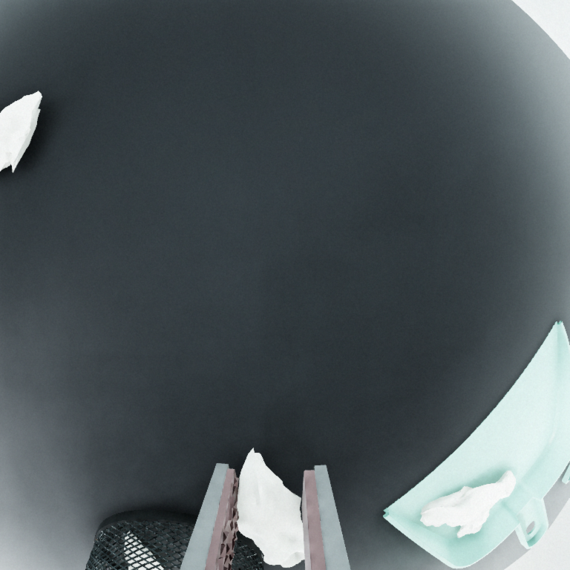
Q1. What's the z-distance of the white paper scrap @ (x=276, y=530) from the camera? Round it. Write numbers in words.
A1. Seven centimetres.

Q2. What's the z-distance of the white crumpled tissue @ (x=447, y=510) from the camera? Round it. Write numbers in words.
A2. Eleven centimetres.

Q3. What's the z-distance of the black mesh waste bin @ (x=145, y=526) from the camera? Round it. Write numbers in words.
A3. Eight centimetres.

